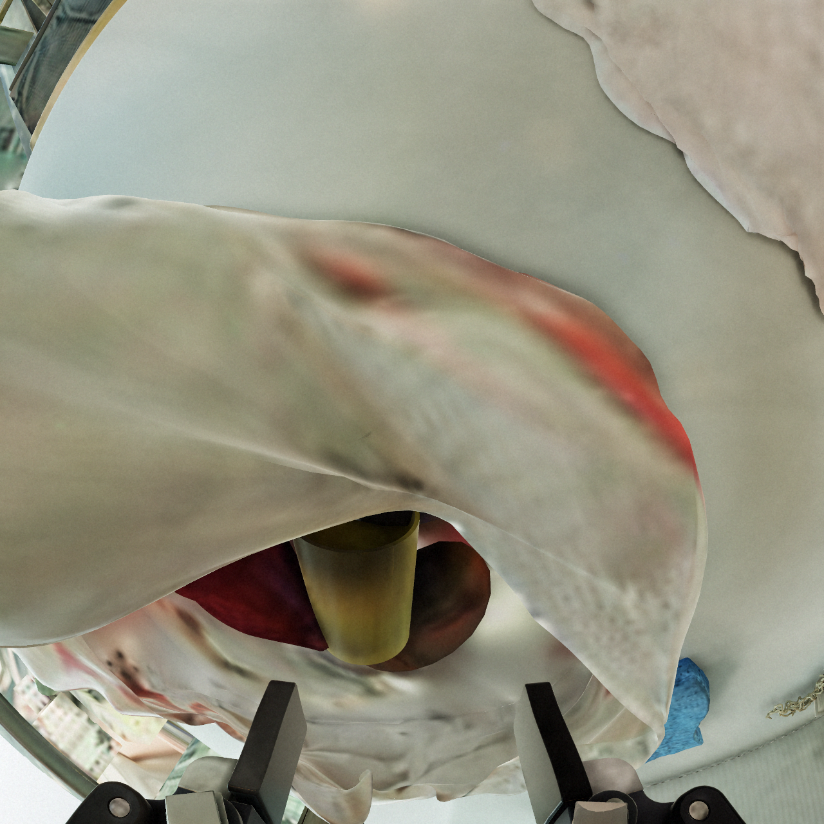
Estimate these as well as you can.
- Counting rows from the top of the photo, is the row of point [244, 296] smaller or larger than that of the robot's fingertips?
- smaller
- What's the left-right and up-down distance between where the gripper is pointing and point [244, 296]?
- 3.9 centimetres left, 10.4 centimetres up
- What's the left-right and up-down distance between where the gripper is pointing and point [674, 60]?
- 8.0 centimetres right, 18.5 centimetres up
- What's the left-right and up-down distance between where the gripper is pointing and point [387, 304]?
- 0.6 centimetres left, 10.1 centimetres up
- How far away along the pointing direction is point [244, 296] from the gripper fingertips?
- approx. 1.7 centimetres
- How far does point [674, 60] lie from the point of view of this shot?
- approx. 7.2 centimetres
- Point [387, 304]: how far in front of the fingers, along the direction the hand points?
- approx. 2.9 centimetres
